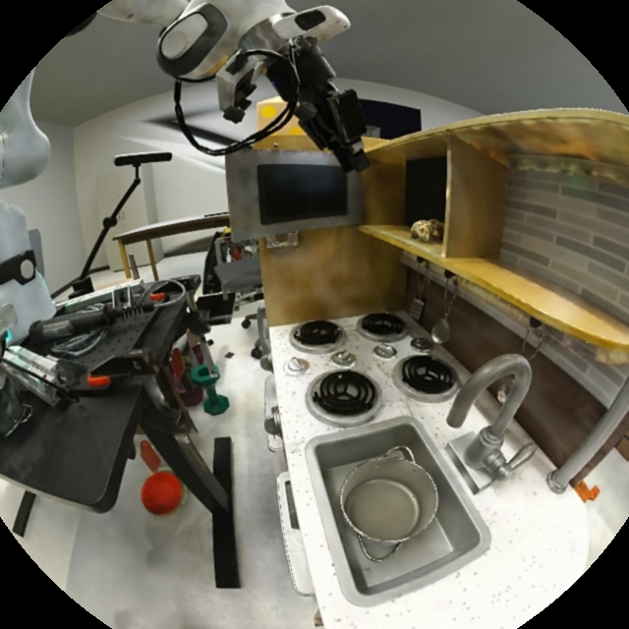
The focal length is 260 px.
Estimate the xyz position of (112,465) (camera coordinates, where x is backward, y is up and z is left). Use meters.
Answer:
(-0.153, -0.136, 0.182)

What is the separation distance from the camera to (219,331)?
175.7 cm

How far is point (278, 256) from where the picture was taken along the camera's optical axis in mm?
576

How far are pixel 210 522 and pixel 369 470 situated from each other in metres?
0.700

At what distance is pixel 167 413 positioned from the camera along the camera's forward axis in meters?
0.273

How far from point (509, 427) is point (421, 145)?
0.491 meters

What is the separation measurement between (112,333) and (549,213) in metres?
0.673

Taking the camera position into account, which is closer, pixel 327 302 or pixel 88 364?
pixel 88 364

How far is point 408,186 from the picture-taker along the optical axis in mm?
544

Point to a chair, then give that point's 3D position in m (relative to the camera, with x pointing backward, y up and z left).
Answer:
(242, 279), at (-1.227, 0.172, 0.356)

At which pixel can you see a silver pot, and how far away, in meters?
[384, 496], 0.309 meters

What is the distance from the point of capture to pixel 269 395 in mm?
610

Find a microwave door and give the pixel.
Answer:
[288,195]

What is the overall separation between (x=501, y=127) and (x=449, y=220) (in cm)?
14.2

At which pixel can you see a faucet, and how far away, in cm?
(486,372), 18.9 cm

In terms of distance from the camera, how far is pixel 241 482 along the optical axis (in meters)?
0.777

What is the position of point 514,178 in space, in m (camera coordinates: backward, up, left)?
(-0.258, 0.198, -0.291)

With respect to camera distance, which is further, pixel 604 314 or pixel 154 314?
pixel 154 314

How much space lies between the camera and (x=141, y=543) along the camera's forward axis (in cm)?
47.9

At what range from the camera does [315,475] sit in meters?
0.292

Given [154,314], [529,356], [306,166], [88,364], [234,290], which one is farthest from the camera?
[234,290]
